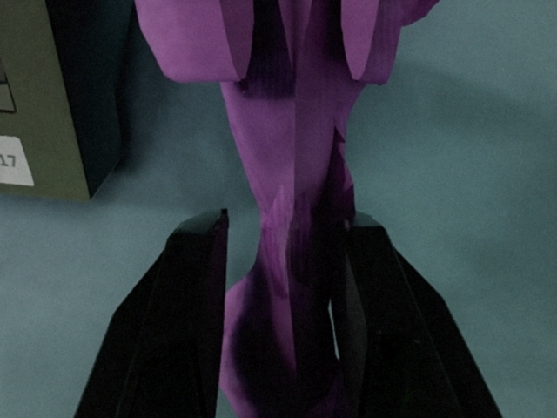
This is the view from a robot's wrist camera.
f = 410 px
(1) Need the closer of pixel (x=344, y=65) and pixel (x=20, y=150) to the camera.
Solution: pixel (x=344, y=65)
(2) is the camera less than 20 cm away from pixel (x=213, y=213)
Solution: yes
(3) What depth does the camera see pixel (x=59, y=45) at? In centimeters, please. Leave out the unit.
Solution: 10.1
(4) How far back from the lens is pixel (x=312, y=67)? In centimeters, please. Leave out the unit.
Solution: 6.6
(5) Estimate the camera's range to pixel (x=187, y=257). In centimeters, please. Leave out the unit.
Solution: 7.2
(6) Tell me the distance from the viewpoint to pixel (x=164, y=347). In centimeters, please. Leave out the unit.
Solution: 5.6
